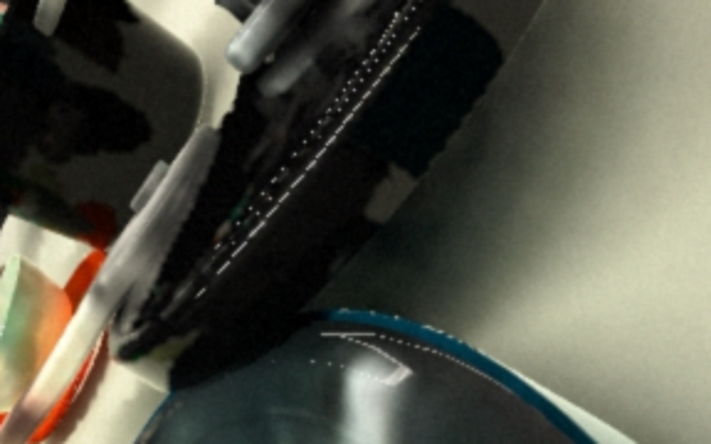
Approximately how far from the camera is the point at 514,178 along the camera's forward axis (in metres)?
0.10

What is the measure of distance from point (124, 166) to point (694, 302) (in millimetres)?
193

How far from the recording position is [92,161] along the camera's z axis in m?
0.20

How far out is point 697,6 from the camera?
0.10m

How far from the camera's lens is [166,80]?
0.22 meters

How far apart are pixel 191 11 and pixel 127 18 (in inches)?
5.02

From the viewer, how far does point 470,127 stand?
11.7 cm

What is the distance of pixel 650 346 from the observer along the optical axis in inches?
2.95

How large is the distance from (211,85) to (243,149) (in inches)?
7.03

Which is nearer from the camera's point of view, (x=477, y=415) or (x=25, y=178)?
(x=477, y=415)

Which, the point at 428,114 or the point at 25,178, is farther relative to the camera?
the point at 25,178

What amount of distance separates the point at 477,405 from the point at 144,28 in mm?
222

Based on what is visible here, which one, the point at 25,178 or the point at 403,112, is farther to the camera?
the point at 25,178

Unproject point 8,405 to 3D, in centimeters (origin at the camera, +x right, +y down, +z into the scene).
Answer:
(-15.7, 8.1, 20.4)

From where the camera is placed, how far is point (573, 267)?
0.285 feet

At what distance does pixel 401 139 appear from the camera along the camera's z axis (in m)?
0.07

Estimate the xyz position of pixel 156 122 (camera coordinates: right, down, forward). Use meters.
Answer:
(-0.083, -0.040, 0.214)
